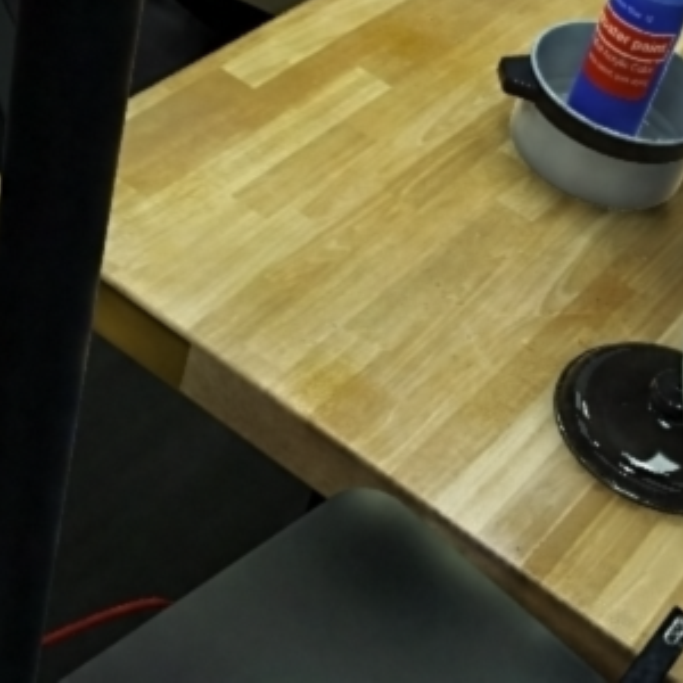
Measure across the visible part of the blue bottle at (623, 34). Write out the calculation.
Real size: about 5.0 cm
Edges: (596, 24), (671, 54)
Size in the image = sqrt((671 - 596)^2 + (54 - 24)^2) = 81 px
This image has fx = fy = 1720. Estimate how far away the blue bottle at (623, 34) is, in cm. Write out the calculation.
Depth = focal length * real size / size in the image = 1720 * 5.0 / 81 = 106.2 cm
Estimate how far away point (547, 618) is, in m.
0.850
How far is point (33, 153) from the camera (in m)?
0.412
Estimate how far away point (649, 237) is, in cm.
107.3
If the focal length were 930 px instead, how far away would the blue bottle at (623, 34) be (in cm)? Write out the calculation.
Depth = focal length * real size / size in the image = 930 * 5.0 / 81 = 57.4 cm
